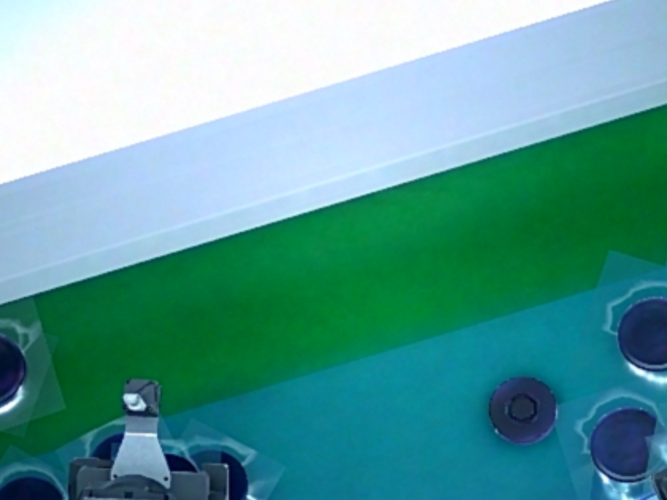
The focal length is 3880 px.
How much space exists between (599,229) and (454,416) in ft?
0.65

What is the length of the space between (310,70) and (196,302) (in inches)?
19.49

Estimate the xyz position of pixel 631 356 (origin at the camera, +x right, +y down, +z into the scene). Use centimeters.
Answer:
(24.0, 8.6, 312.4)

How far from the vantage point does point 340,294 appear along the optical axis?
3.19 meters

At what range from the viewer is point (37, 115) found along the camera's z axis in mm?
2757

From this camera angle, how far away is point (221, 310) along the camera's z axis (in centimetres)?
319.4

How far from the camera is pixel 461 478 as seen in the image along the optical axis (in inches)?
122.77

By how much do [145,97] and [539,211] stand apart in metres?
0.54

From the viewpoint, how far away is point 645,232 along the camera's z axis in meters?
3.17

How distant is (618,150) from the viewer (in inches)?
126.05

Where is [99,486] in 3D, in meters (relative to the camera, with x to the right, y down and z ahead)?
(-0.179, 0.181, 2.970)

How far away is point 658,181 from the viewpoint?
318.8 cm

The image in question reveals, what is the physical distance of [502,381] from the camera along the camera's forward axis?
3143mm

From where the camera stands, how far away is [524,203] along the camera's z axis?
319.5 centimetres

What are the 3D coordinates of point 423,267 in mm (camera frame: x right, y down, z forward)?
(74, 14, 3186)
